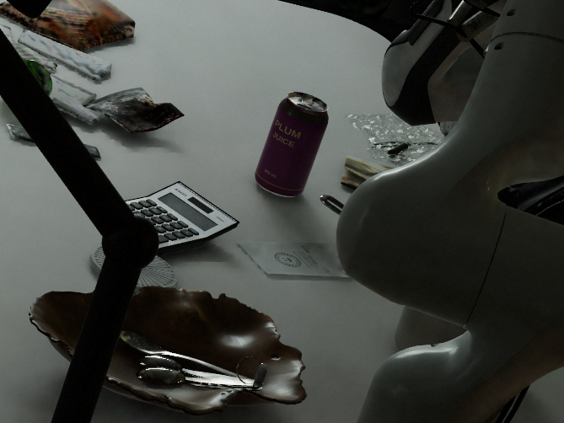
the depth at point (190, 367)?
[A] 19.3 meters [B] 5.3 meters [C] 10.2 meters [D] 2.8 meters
[D]
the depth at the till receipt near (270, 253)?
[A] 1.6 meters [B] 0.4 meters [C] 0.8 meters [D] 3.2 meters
[D]
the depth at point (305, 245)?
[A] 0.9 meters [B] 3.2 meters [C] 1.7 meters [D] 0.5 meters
[B]
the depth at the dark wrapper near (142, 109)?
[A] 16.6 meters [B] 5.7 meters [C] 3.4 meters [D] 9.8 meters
[C]
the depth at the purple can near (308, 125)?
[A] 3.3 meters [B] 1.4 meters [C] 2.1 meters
[A]
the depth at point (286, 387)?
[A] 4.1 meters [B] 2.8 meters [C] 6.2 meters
[B]
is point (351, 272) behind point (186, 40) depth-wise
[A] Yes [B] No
[B]
